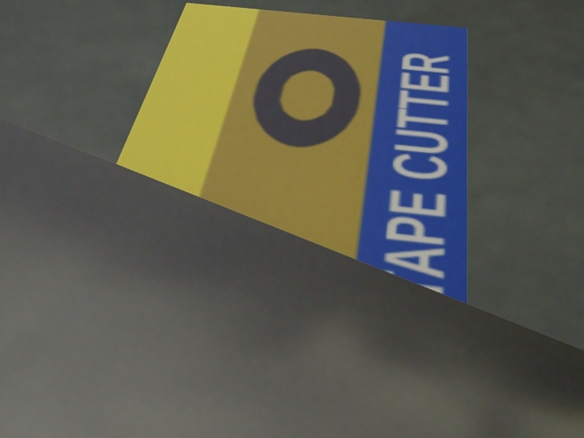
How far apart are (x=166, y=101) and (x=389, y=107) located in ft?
0.191

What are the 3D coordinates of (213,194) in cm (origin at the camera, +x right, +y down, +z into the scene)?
(-1.8, -0.6, 24.4)

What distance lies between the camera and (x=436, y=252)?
9.07 inches

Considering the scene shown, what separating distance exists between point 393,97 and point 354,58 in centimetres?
2.2

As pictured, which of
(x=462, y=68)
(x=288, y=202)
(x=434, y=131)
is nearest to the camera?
(x=288, y=202)

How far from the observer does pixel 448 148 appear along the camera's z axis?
261mm

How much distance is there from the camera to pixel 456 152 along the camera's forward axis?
260mm

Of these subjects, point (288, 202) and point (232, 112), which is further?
point (232, 112)

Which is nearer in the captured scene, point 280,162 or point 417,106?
point 280,162

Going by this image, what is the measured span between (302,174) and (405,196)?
2.5 centimetres

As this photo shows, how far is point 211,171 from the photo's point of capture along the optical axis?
25.1 centimetres

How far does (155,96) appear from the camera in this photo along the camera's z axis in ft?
0.904

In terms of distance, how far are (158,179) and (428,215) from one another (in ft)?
0.208

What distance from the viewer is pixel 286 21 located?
30.9 centimetres

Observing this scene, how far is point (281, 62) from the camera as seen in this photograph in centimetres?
29.1

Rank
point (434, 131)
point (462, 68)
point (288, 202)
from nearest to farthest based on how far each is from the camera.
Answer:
point (288, 202)
point (434, 131)
point (462, 68)

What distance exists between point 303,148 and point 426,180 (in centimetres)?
3.2

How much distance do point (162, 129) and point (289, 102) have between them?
35mm

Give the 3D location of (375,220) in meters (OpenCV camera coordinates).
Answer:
(0.019, 0.000, 0.238)

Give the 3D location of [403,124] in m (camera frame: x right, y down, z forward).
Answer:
(0.029, -0.024, 0.269)

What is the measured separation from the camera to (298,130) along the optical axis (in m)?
0.265

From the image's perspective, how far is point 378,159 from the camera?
0.842 feet

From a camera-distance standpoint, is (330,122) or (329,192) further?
(330,122)
